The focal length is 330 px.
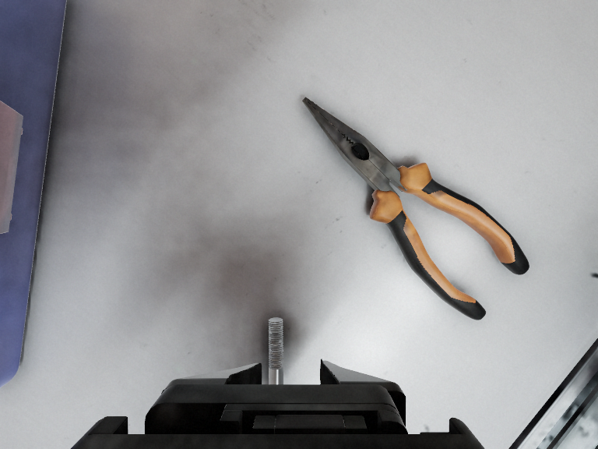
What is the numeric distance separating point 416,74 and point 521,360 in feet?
0.619

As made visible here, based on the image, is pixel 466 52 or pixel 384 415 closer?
pixel 384 415

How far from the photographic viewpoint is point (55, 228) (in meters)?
0.199

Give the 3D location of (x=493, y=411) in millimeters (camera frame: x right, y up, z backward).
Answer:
(122, -117, -208)

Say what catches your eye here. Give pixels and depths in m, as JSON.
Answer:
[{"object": "silver bolt", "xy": [278, 349], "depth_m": 0.195}]

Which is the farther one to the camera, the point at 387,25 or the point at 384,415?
the point at 387,25

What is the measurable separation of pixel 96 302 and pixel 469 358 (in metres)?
0.231

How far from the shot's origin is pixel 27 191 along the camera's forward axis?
0.183 meters

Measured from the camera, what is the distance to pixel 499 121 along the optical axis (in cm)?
20.4

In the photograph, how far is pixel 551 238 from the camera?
0.678ft

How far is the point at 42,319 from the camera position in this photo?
0.657 feet

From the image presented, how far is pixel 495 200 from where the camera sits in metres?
0.205

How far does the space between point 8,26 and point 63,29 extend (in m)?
0.046

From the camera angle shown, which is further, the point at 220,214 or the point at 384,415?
the point at 220,214

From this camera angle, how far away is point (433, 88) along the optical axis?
203mm

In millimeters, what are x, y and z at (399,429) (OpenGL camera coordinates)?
(26, -52, -85)

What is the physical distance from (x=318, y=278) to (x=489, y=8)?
0.194 m

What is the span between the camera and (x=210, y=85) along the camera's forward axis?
0.655 feet
